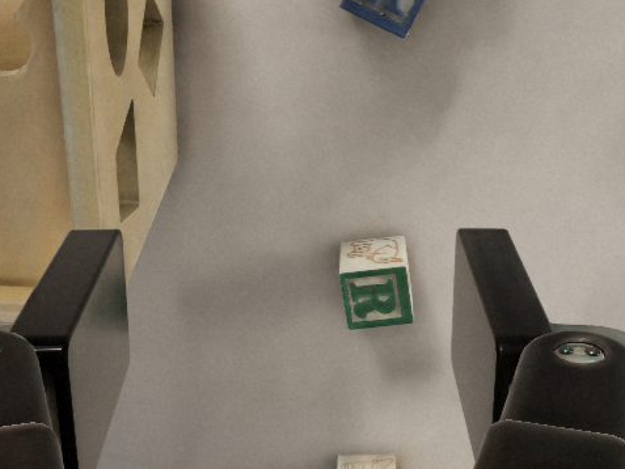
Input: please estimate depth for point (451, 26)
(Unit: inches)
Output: ~17.9 inches
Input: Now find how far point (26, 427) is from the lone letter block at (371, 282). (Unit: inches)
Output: ~15.5 inches
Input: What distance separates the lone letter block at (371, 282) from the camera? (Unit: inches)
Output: ~18.9 inches
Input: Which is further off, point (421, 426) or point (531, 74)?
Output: point (421, 426)
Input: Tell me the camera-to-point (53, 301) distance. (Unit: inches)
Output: ~5.0 inches
